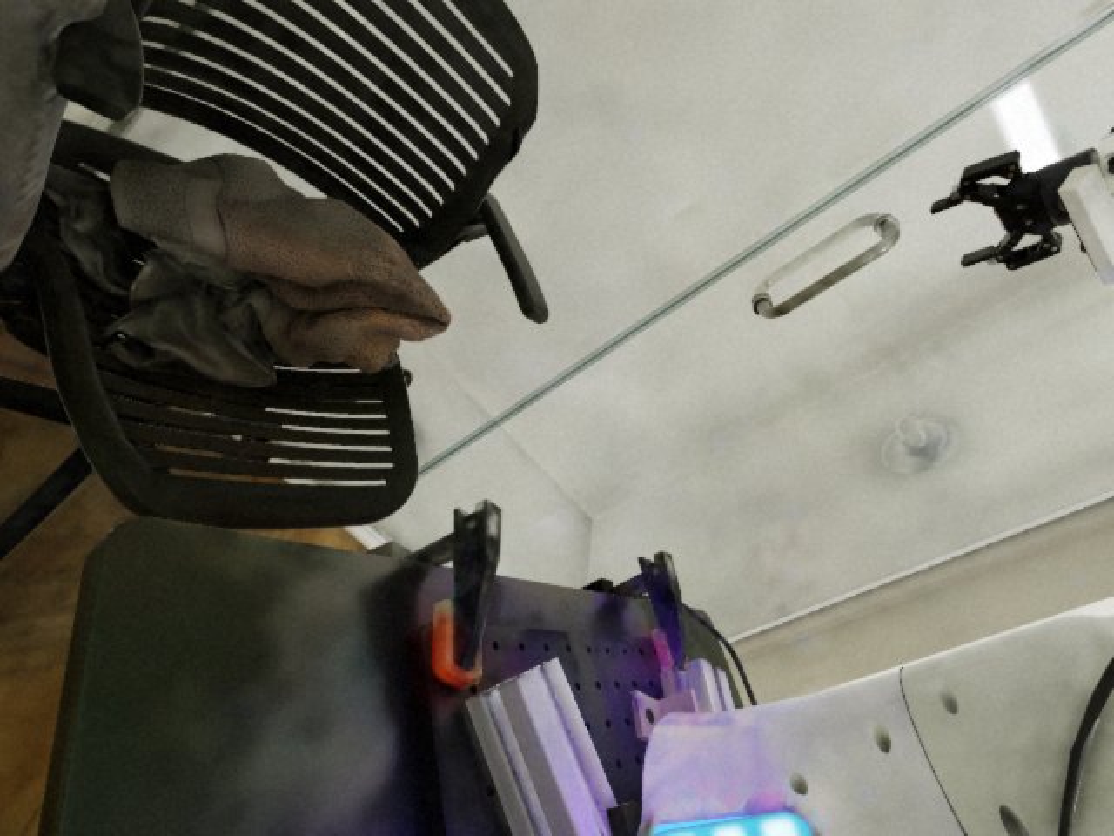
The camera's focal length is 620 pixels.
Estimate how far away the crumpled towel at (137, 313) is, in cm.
59.6
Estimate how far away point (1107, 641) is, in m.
0.27
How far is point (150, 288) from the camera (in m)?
0.61
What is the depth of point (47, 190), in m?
0.57
